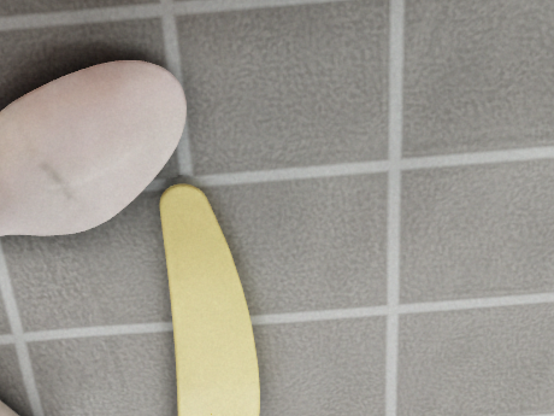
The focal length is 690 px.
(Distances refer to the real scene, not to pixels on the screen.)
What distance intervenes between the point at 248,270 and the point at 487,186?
6.0cm

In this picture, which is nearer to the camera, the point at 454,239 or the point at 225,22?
the point at 225,22

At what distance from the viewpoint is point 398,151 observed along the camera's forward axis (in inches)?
6.25

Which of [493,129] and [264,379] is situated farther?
[264,379]

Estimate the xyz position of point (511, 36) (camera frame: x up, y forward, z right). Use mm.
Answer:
(36, 150, 50)

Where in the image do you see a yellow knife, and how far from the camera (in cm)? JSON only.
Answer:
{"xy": [202, 304], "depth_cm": 16.6}

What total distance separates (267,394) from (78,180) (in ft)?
0.265

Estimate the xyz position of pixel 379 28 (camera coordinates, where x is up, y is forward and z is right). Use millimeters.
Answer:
(38, 147, 22)

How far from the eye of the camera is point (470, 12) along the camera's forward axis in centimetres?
14.8

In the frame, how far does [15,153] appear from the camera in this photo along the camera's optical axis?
14.0cm

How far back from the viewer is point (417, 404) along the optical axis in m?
0.189

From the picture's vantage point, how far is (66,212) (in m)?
0.147

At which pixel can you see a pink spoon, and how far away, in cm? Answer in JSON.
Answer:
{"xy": [90, 164], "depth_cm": 14.1}

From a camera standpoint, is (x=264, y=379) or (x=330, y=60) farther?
(x=264, y=379)

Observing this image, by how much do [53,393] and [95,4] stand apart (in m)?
0.102

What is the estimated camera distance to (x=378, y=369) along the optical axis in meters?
0.183

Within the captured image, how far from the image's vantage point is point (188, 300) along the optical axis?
166 millimetres

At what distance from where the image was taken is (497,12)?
14.8 cm

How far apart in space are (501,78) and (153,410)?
0.121m
